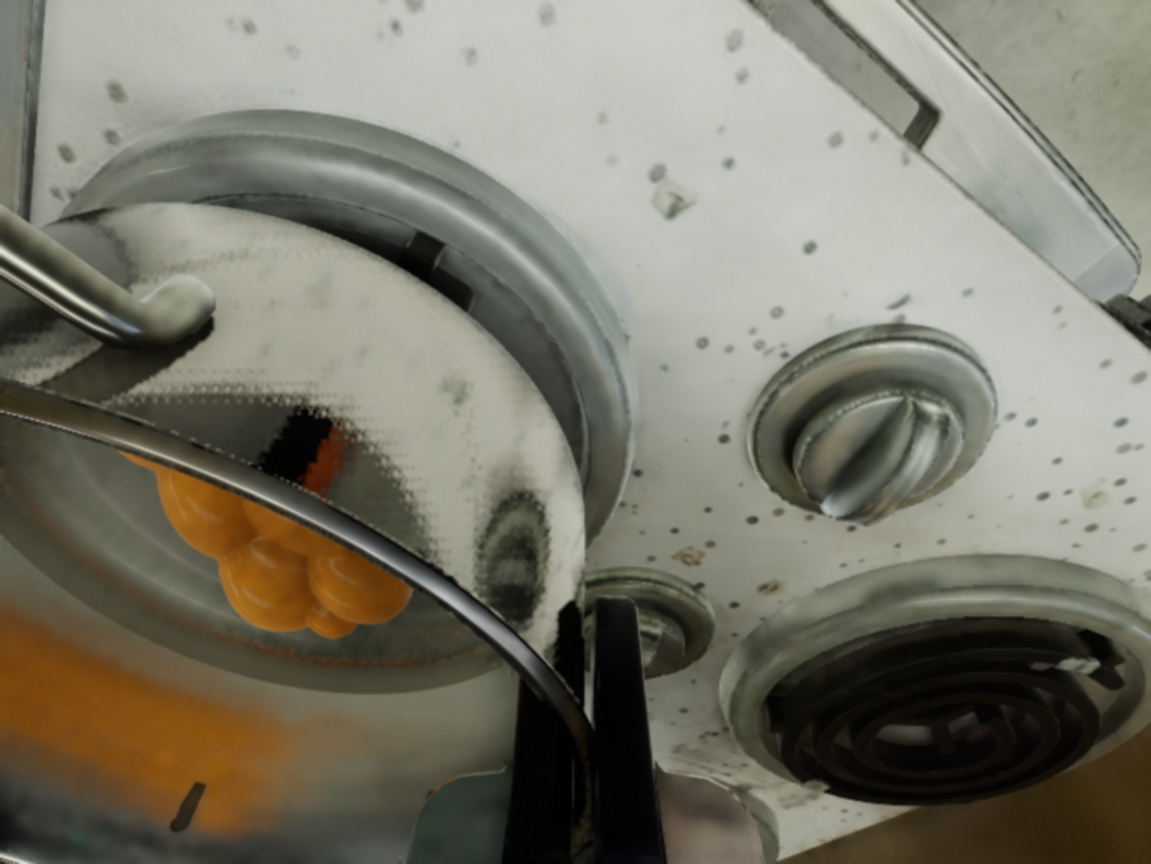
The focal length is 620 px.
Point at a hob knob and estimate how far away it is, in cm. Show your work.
Pixel: (847, 462)
Endpoints: (806, 493), (949, 401)
Apparent size = √((949 − 806)² + (493 − 401)²) = 170 px
True size ≈ 3.5 cm
Distance from the camera = focal length × true size ÷ apparent size = 620 × 3.5 ÷ 170 = 12.8 cm
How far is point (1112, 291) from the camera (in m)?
0.259
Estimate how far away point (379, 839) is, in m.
0.130
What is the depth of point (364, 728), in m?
0.150
